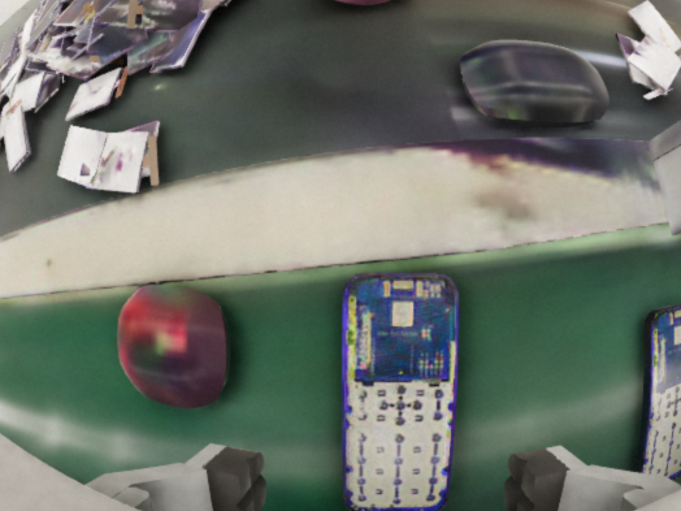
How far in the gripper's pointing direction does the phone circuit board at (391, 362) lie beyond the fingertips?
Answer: 6 centimetres
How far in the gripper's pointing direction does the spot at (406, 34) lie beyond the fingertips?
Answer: 7 centimetres
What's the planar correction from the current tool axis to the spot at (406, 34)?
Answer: right 1 centimetre, then up 20 centimetres
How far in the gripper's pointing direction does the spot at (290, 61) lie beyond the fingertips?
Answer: 7 centimetres
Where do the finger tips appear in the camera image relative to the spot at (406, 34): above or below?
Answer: below
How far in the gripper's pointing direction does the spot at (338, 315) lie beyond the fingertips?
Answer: 7 centimetres
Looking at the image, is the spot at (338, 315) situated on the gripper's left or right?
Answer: left
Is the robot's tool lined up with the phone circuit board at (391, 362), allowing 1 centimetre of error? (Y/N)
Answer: N
